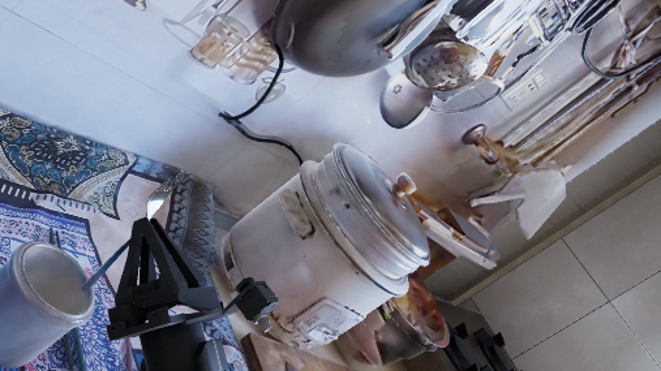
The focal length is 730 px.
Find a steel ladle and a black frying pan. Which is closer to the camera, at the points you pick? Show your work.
Steel ladle: at (408, 108), depth ~ 110.3 cm
Black frying pan: at (339, 30), depth ~ 89.1 cm
Compare the depths: 89.1 < 110.3
Closer to the camera: black frying pan
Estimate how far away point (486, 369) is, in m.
1.643
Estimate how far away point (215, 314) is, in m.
0.615
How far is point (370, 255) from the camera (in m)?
1.093
